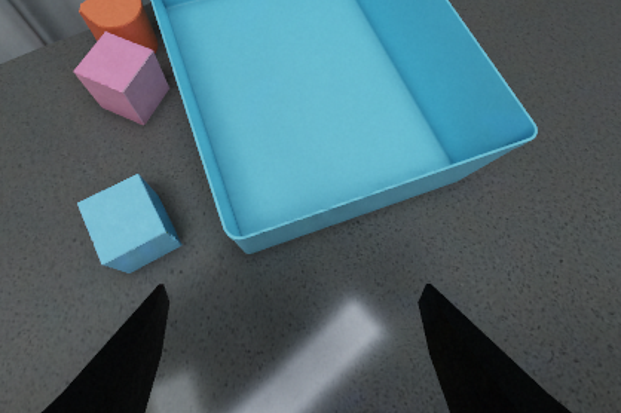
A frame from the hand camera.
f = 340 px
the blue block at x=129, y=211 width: 2.5 in
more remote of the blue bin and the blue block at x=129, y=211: The blue bin
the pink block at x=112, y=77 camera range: 12.4 in
